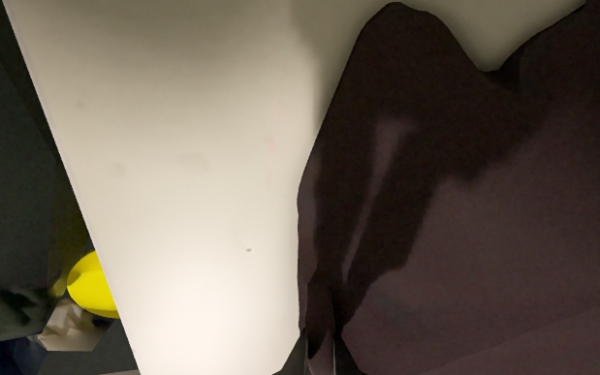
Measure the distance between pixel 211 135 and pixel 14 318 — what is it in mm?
844

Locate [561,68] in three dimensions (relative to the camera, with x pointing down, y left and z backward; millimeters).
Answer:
(-37, -82, -146)

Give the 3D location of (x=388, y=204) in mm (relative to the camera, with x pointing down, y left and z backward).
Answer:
(6, -30, -160)

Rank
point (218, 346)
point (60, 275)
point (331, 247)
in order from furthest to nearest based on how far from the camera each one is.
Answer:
1. point (60, 275)
2. point (218, 346)
3. point (331, 247)

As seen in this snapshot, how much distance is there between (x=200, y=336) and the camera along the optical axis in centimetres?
19.4

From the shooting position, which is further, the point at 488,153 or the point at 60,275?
the point at 60,275

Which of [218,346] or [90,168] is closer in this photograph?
[90,168]

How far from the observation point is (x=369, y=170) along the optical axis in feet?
0.514

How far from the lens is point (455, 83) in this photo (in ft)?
0.481

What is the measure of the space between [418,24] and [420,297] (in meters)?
0.091

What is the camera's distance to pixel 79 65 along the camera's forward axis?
0.512ft

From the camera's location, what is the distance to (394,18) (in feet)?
0.477

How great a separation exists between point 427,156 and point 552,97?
4.3 centimetres

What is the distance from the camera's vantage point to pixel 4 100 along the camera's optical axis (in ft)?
2.283

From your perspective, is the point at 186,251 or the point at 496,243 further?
the point at 186,251

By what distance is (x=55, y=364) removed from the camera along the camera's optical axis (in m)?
1.153

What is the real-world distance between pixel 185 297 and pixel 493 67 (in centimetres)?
14.0

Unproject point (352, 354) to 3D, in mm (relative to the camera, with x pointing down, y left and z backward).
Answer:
(60, -19, -168)

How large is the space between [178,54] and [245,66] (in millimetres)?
21

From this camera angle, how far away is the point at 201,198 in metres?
0.172

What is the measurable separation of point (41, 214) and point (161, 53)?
715mm

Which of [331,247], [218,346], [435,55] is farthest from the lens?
[218,346]

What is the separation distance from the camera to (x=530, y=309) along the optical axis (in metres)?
0.165
